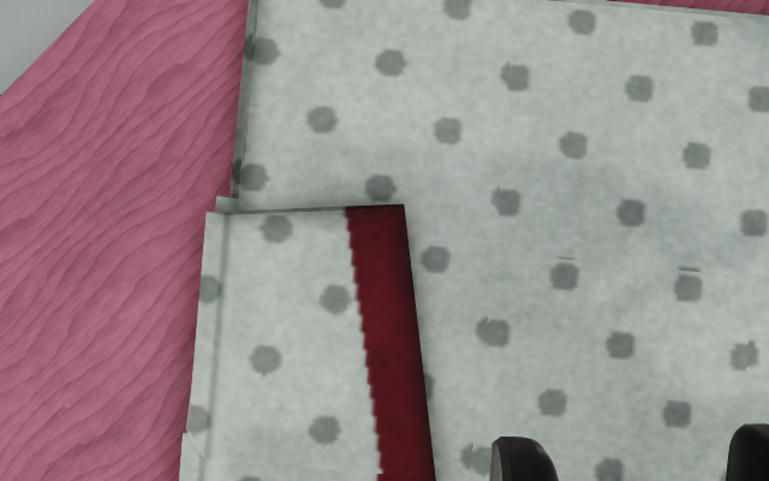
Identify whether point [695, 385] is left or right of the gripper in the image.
right
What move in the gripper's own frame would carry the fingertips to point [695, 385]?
right: 0.06 metres, down: 0.04 metres, forward: 0.09 metres
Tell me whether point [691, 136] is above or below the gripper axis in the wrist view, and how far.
up: 0.03 metres
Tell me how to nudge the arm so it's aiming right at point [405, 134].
left: 0.03 metres, up: 0.03 metres
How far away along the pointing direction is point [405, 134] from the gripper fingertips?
around 0.12 metres
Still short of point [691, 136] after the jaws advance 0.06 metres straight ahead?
yes
